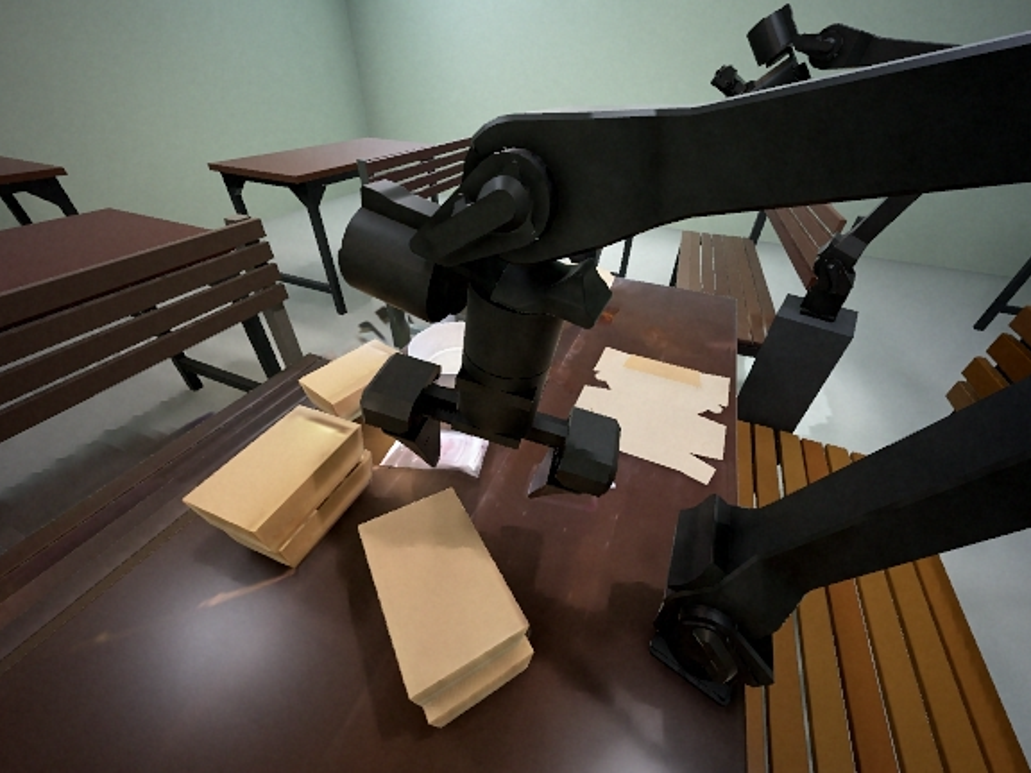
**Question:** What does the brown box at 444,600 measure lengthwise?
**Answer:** 0.131 m

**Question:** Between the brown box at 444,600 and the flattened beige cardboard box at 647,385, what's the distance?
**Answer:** 0.461 m

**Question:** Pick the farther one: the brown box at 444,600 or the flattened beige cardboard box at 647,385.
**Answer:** The flattened beige cardboard box

